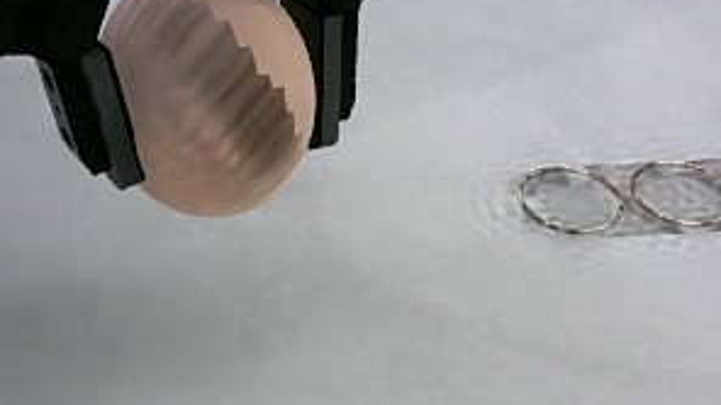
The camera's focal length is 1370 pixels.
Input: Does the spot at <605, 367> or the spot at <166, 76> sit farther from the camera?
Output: spot at <605, 367>
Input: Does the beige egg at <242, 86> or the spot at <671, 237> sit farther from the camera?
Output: spot at <671, 237>
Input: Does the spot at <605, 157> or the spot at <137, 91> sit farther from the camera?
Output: spot at <605, 157>
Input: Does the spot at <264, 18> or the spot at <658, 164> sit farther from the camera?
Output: spot at <658, 164>
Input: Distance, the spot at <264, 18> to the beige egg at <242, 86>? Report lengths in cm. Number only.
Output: 1.9
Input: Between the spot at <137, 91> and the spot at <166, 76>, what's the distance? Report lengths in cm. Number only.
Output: 0.9
